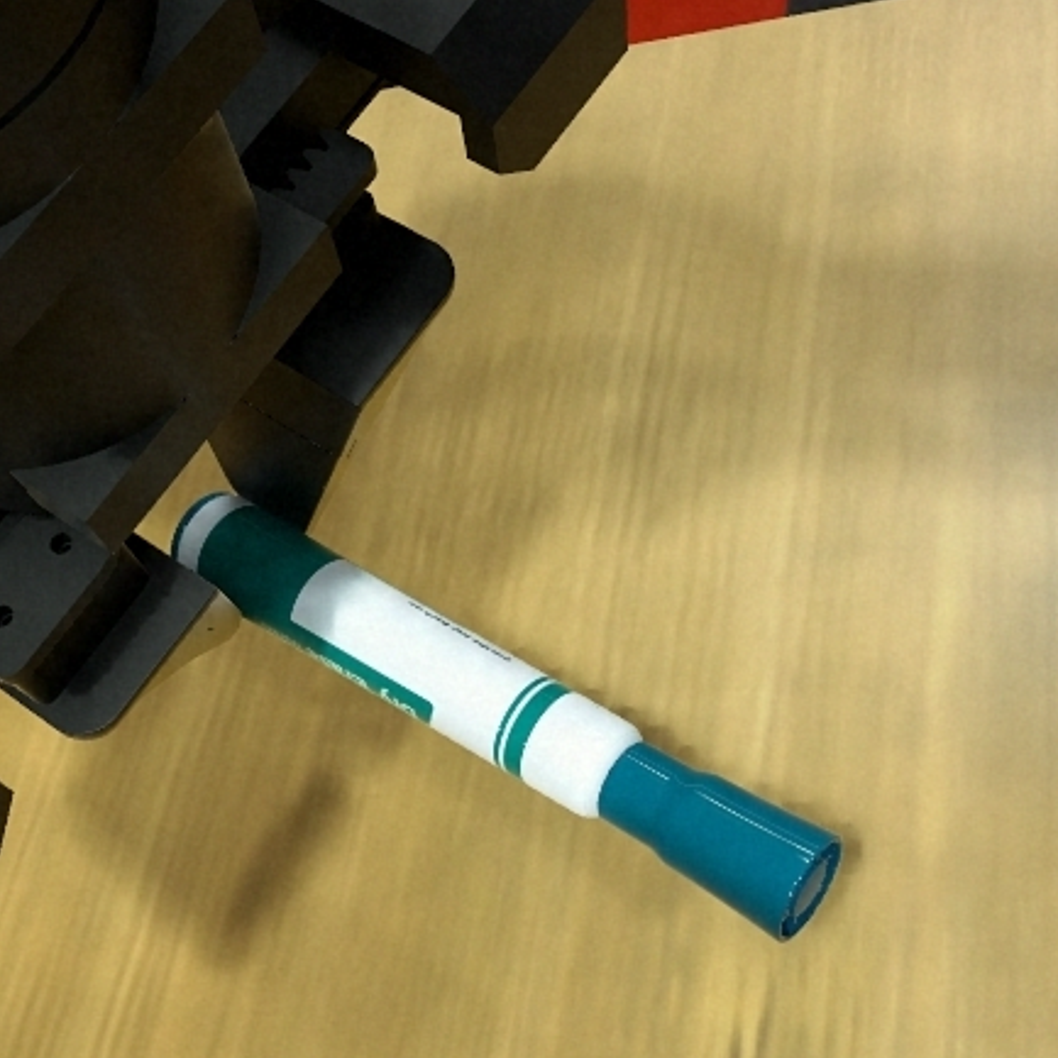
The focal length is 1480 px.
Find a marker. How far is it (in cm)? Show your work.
Location: (455, 687)
Edges: (374, 693), (426, 606)
Size in pixels = √((426 − 374)² + (693 − 606)²) = 101 px
Physical size ≈ 1.7 cm
Depth = focal length × physical size / size in pixels = 1480 × 1.7 / 101 = 24.9 cm
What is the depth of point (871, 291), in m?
0.327
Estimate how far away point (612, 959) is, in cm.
27.5
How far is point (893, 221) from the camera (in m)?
0.334
